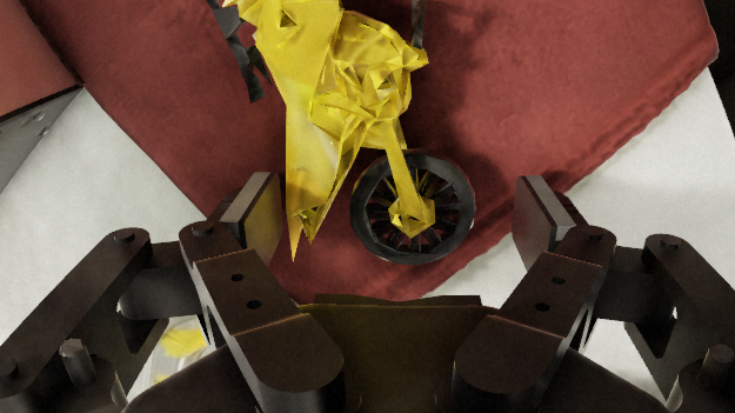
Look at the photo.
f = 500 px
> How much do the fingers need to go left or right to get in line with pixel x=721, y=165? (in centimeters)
Right 12.4 centimeters
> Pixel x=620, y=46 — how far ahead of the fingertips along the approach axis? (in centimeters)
0.6 centimeters
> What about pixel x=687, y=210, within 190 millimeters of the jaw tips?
Yep
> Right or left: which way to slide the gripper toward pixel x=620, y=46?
Right
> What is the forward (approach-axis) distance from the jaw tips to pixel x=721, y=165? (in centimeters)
1.1 centimeters
